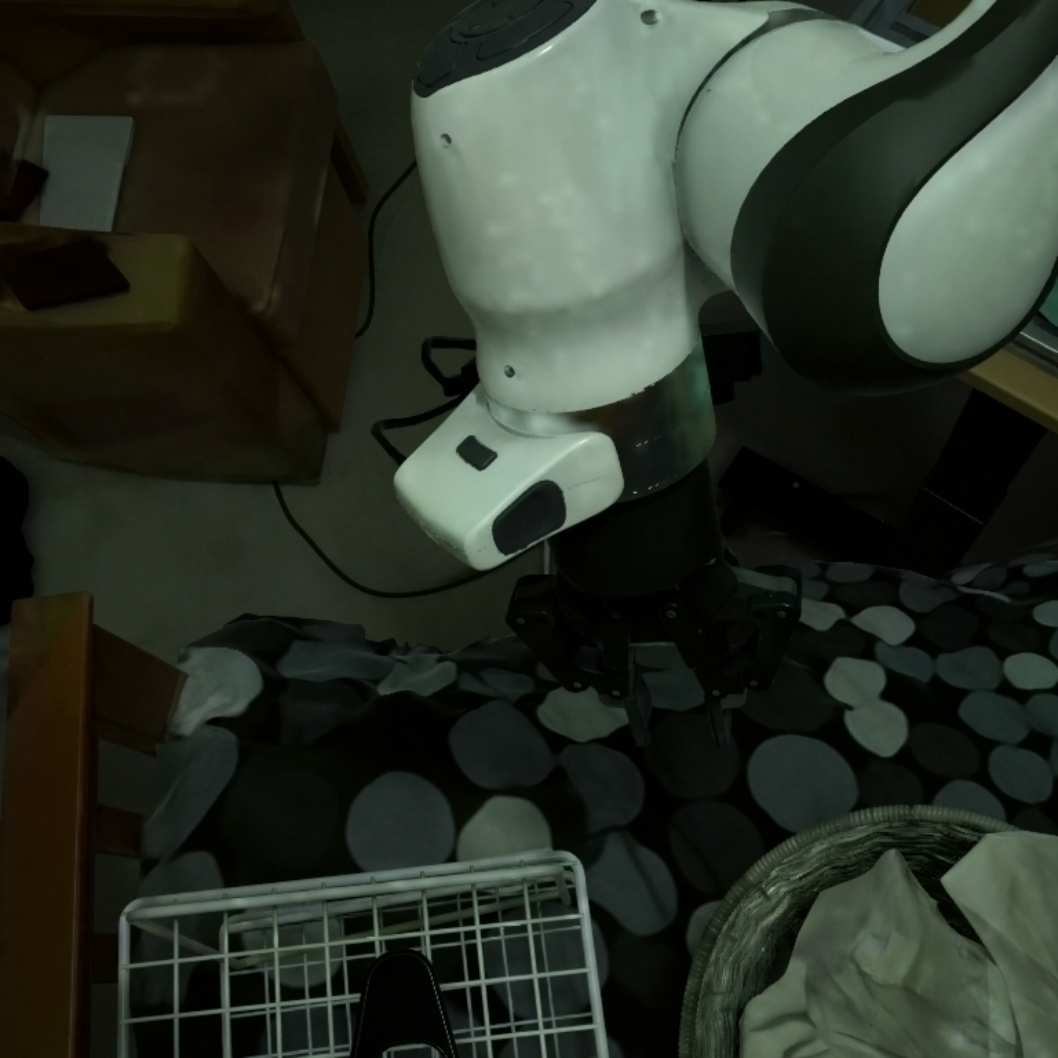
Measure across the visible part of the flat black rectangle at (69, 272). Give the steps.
True span: about 12.7 cm
Endpoints: (8, 286), (112, 263)
Apparent span = sqrt((112 - 8)^2 + (286 - 263)^2) = 107 px
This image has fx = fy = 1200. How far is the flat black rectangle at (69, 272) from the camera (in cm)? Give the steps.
Distance = focal length * true span / apparent span = 1200 * 12.7 / 107 = 142.4 cm
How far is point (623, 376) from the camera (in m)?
0.430
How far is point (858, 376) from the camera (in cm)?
36.8
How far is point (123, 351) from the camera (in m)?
1.474
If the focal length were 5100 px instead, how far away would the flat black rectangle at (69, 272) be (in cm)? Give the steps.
Distance = focal length * true span / apparent span = 5100 * 12.7 / 107 = 605.3 cm
